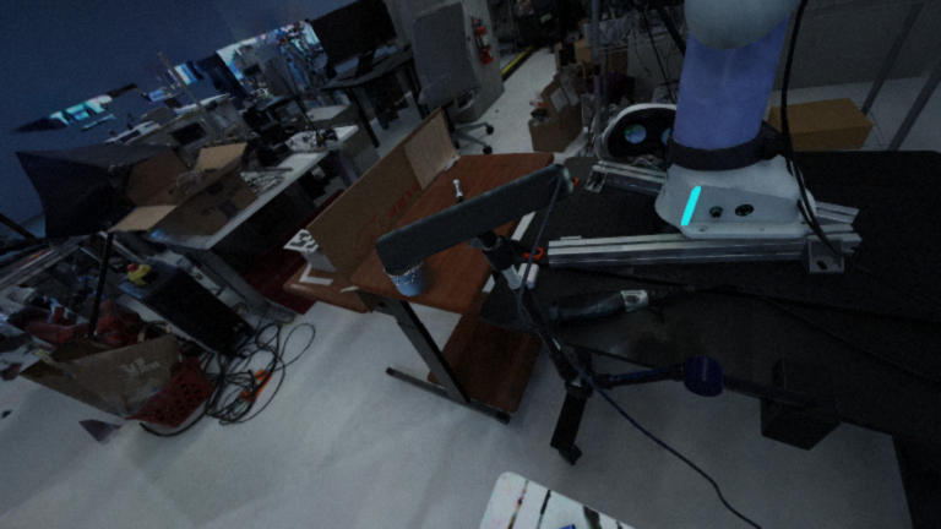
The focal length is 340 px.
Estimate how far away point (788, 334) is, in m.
0.487
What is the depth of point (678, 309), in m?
0.562
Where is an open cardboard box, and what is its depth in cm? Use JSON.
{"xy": [213, 196], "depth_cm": 158.4}
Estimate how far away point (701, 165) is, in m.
0.517
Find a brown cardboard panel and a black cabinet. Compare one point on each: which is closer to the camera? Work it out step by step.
Brown cardboard panel: at (390, 196), depth ≈ 93.8 cm
Black cabinet: at (175, 290), depth ≈ 164.8 cm
Depths: 93.8 < 164.8
Closer to the camera: brown cardboard panel
